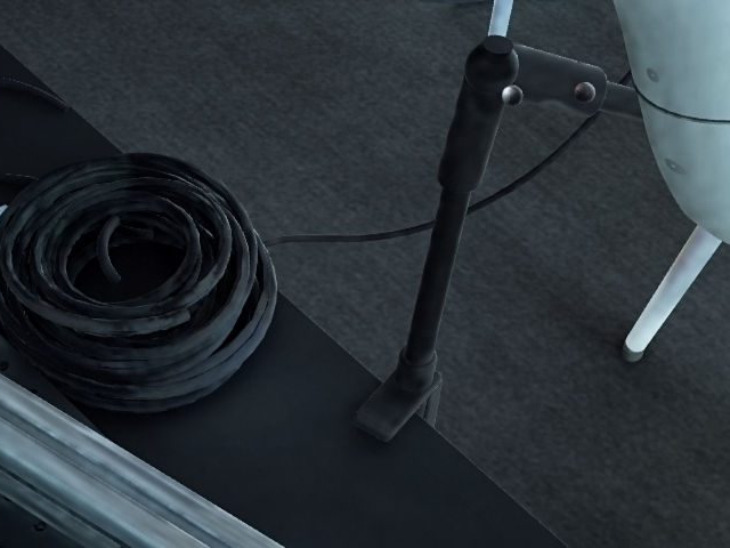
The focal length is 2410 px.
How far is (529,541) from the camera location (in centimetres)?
125.6

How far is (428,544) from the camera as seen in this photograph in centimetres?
124.8

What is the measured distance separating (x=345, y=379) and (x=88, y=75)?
151.5 cm

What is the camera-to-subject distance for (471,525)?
126.0 cm

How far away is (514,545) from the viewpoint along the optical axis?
4.111ft

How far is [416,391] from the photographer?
4.299 ft

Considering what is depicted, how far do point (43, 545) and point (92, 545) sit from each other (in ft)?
0.087

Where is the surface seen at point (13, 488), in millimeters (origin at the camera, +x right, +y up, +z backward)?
(-178, -108, -1217)

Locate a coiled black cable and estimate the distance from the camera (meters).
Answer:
[245, 267], 1.330 meters

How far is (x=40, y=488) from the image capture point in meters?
1.202

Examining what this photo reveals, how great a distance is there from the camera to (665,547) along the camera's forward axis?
234.9 cm

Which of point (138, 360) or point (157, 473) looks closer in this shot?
point (157, 473)

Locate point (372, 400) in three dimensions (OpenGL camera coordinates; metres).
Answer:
(0.004, -0.068, -1.304)

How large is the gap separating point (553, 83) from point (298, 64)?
5.471 feet

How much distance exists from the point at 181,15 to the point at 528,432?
2.451 feet

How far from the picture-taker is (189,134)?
8.942 ft

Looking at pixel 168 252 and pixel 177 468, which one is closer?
pixel 177 468

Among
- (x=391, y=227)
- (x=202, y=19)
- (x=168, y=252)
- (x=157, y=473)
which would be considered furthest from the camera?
(x=202, y=19)
